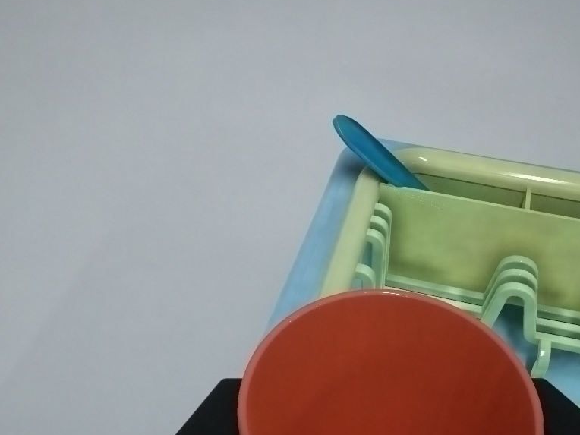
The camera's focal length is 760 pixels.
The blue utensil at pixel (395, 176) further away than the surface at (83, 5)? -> No.
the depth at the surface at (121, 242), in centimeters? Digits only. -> 43.8
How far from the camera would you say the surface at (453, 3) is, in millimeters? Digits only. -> 628
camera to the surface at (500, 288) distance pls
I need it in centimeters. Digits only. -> 29.5
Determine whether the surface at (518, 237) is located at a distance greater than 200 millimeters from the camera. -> Yes.
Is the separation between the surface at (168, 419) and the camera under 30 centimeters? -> No.
